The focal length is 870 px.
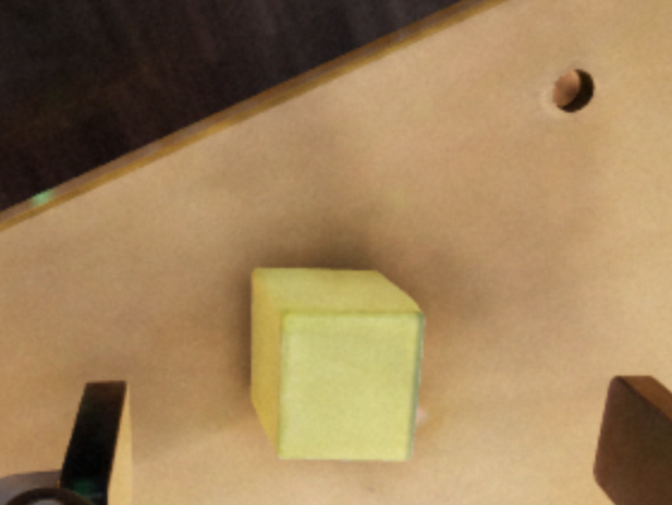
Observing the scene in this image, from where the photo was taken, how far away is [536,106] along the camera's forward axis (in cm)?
19.7

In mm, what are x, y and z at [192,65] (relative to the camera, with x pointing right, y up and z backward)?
(-149, 189, -889)

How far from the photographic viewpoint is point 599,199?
0.207 meters

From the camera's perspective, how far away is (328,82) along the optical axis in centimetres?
18.7

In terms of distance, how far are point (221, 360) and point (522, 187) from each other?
3.09 inches

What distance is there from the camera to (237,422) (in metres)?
0.208

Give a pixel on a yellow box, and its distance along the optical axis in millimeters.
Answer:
(345, 391), 178 millimeters

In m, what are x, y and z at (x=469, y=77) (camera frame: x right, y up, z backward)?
(0.027, 0.036, -0.193)

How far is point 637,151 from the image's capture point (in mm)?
205

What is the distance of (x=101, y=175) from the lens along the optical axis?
187 millimetres

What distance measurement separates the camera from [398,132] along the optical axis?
19.3cm

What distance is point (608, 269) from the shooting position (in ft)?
0.697
